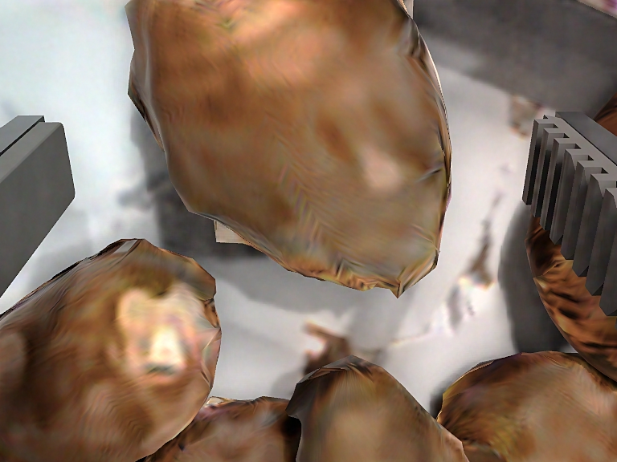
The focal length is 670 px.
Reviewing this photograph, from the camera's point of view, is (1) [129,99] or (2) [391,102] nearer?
(2) [391,102]

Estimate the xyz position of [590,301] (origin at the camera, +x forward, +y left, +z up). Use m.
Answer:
(0.127, -0.054, -0.013)

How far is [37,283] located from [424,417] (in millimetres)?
86

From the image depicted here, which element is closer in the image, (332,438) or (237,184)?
(237,184)

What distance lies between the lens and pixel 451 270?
0.491 ft

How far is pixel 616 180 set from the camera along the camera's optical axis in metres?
0.07

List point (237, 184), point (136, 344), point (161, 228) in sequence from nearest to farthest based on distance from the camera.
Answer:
point (237, 184), point (136, 344), point (161, 228)

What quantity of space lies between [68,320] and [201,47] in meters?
0.06

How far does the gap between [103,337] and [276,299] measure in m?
0.04

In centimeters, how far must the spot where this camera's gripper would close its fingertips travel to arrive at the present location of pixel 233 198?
1.1

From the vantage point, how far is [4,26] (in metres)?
0.12

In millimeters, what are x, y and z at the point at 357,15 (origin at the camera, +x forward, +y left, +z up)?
(92, -7, 30)

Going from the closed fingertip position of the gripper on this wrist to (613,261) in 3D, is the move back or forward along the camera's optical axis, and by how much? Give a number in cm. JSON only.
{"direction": "back", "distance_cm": 2.7}

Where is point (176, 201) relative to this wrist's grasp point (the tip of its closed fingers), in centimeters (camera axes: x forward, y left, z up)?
(4.4, 2.6, -0.4)

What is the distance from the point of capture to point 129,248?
133mm

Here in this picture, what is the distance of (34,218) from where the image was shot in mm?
82

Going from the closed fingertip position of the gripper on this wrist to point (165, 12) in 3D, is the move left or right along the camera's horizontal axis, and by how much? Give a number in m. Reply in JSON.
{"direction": "left", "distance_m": 0.018}

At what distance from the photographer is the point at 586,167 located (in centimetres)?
7.5

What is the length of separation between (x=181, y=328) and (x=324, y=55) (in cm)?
6.0

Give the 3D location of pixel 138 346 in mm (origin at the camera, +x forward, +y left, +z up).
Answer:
(118, 30, -20)

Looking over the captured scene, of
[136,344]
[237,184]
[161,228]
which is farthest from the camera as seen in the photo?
[161,228]

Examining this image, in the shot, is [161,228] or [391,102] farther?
[161,228]

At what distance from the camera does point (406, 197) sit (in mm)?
102

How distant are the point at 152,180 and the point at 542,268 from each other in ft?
0.27

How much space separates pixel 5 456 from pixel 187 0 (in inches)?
3.63

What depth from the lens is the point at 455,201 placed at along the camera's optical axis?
142 mm

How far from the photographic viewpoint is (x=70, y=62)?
0.412 ft
